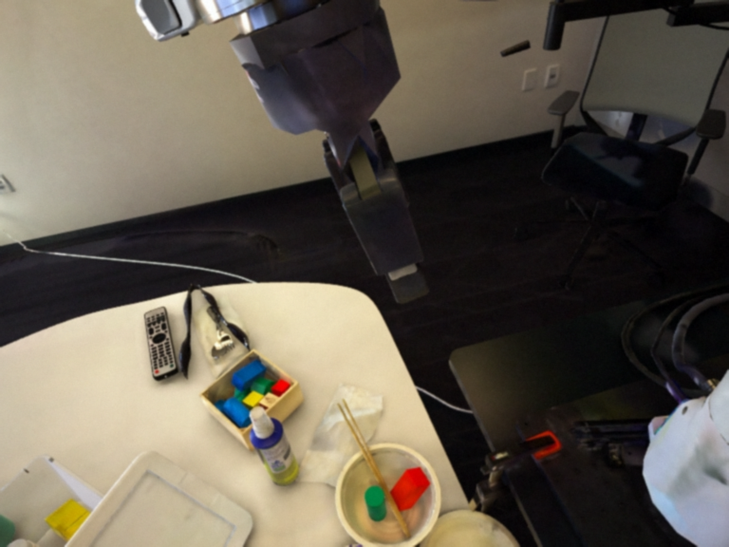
> What is the distance between the spray bottle @ x=281, y=462 and the green cylinder block @ x=378, y=501, measured point to point?
a. 16 cm
b. 33 cm
a.
> Is it more than 110 cm from the camera to the yellow block @ x=65, y=512?
a. Yes
b. No
b.
> Depth estimate for the chair @ x=649, y=165, please.
a. 78 cm
b. 118 cm
c. 51 cm
d. 180 cm
d.
> Is the red block @ x=405, y=488 less than 30 cm out from the lens?
a. No
b. Yes
a.
> In three-dimensional space, how far apart are the spot at pixel x=442, y=520 and the red block @ x=405, y=488?
a. 22 cm
b. 12 cm
c. 7 cm
d. 37 cm
c.
> what depth is the spray bottle @ x=281, y=462 at
a. 41 cm
b. 68 cm
b.
